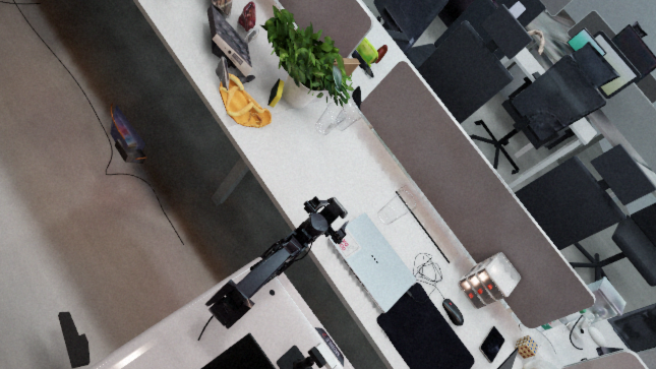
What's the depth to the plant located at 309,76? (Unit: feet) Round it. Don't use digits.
six feet
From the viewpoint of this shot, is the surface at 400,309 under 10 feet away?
yes
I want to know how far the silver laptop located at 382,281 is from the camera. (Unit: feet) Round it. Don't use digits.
five feet
